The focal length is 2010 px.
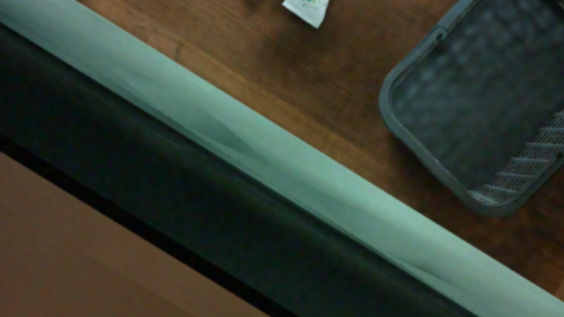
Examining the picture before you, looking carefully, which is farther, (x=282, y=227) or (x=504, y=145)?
(x=504, y=145)

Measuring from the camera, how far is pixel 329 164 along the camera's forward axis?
2.108m

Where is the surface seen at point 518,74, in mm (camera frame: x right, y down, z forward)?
(405, -145, 3459)

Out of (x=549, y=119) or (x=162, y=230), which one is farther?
(x=549, y=119)

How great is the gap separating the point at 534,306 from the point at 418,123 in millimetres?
1329

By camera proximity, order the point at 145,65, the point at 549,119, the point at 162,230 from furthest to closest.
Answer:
1. the point at 549,119
2. the point at 162,230
3. the point at 145,65

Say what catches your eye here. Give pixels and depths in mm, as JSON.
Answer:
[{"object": "dark grey plastic basket", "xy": [490, 48], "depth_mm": 3455}]

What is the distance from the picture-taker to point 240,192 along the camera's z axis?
306.5 cm

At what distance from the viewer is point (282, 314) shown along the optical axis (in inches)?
138.86

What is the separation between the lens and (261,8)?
3.444 meters

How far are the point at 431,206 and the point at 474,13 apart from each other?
1.112ft

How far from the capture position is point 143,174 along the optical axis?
10.009 ft

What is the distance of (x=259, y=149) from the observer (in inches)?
82.72

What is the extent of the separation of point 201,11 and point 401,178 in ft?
1.466

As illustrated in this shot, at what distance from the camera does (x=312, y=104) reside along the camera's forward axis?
3.446m

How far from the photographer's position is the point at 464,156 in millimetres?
3443

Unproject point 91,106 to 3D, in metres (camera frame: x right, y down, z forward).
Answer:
(-0.289, -0.078, 3.046)

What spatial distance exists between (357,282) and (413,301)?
3.59 inches
